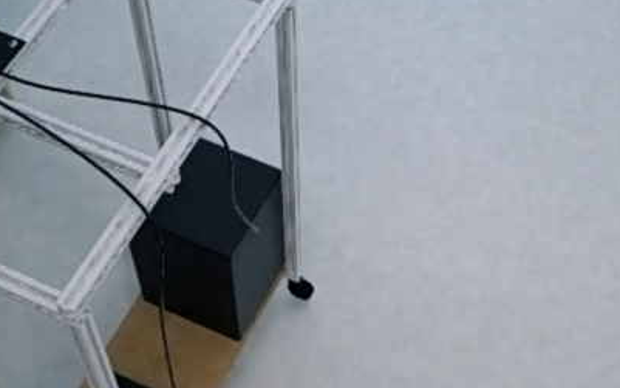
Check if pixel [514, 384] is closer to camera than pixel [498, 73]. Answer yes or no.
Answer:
yes
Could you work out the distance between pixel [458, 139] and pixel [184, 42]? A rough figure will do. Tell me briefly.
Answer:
Pixel [184, 42] lies at a distance from pixel [458, 139] of about 0.6m.
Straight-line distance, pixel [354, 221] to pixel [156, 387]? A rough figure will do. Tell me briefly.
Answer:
Straight-line distance, pixel [354, 221] to pixel [156, 387]: 0.5m.
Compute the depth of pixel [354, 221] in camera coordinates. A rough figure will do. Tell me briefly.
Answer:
The depth of pixel [354, 221] is 2.0m.
